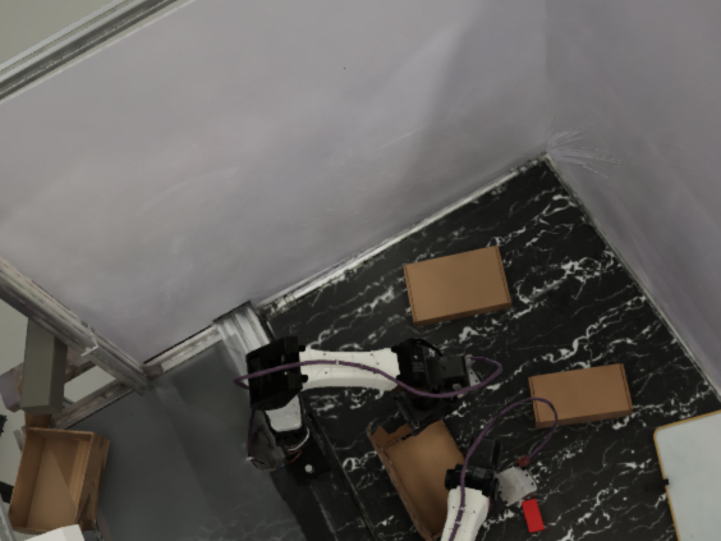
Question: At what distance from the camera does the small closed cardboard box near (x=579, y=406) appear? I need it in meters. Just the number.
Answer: 1.93

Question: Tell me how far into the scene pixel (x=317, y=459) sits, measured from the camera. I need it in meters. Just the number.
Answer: 2.01

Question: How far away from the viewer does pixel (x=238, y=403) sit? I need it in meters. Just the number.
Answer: 2.11

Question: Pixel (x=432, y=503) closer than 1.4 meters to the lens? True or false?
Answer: False

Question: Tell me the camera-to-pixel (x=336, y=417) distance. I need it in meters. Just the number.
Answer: 2.06

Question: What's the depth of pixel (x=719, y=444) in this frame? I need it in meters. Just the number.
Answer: 1.82

